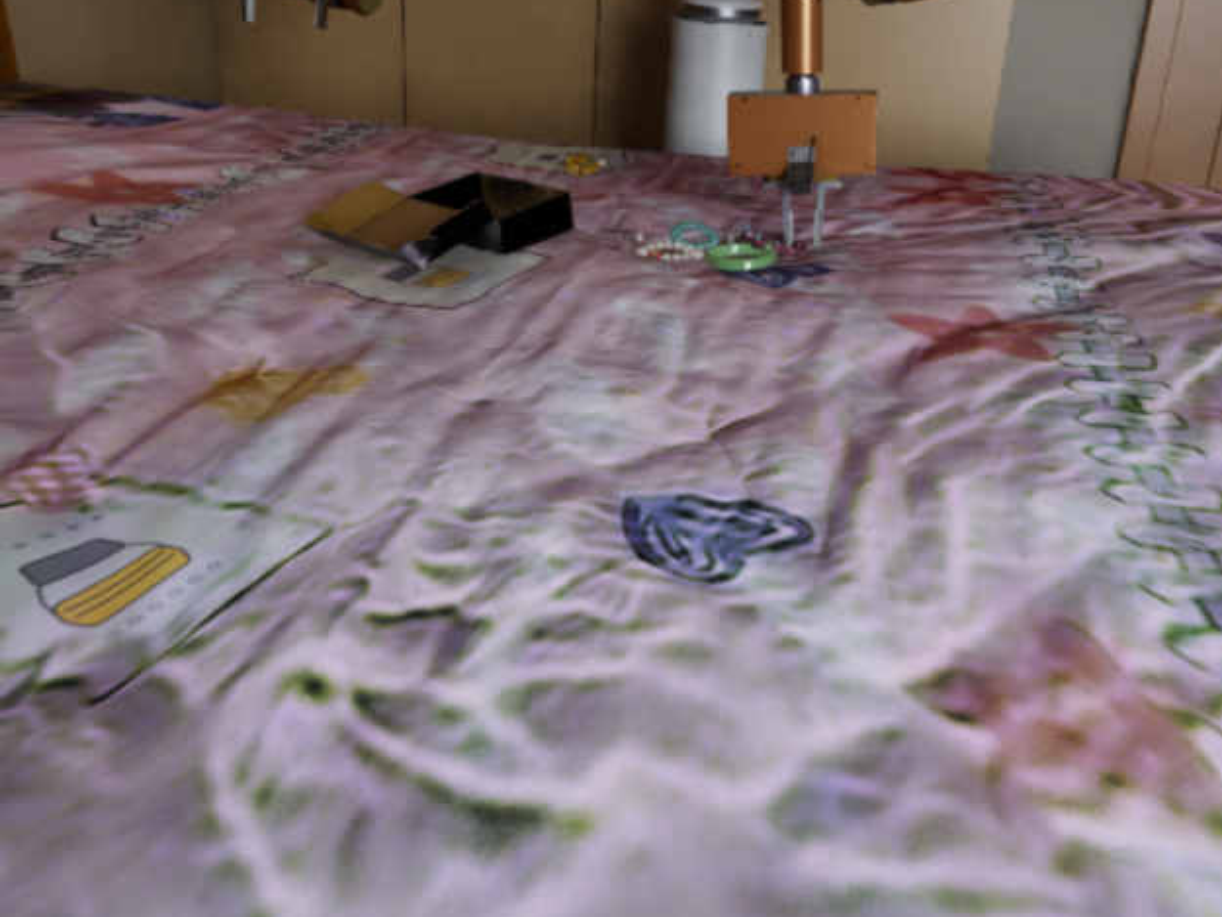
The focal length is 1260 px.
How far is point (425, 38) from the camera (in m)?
2.539
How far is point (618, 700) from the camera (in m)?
0.585
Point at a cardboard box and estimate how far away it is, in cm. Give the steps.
Position in the image: (352, 219)
Endpoints: (318, 232), (572, 209)
Size in the image = sqrt((572 - 318)**2 + (232 - 209)**2) = 255 px
Real size ~ 26.2 cm
Distance from the camera = focal length * real size / size in the image = 1260 * 26.2 / 255 = 129.5 cm
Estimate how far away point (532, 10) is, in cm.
249.1
